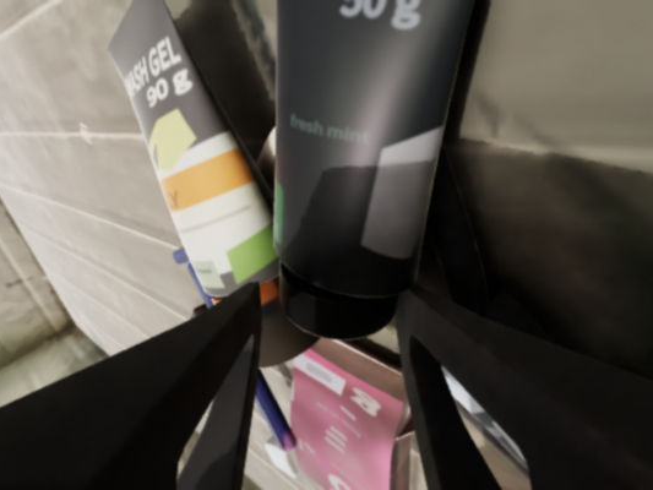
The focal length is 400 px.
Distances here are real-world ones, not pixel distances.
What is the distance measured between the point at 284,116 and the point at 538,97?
51mm

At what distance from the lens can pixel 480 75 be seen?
8.4 centimetres

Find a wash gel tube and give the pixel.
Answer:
(211, 158)

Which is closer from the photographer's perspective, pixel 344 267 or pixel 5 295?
pixel 344 267

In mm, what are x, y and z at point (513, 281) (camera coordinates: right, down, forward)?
(47, 9, 101)

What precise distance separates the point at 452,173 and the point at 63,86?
23.8cm

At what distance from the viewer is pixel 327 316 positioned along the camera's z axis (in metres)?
0.10

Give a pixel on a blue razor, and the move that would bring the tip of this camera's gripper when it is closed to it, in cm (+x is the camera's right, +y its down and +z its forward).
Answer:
(284, 440), offset (-2.1, 8.1, 8.8)

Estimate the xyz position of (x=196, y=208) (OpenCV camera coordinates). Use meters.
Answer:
(-0.037, -0.010, 0.113)

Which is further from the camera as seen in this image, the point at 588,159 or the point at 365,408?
the point at 365,408

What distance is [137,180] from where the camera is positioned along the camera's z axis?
21.9 cm

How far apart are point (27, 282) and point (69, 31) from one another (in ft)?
1.74

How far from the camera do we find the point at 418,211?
0.09 m

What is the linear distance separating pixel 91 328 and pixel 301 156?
587 mm

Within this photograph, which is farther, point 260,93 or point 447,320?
point 260,93

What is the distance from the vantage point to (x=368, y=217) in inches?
3.33

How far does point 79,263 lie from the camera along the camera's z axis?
0.41 m

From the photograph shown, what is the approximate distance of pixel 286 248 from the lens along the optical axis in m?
0.10

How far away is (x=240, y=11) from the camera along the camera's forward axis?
11.6 cm
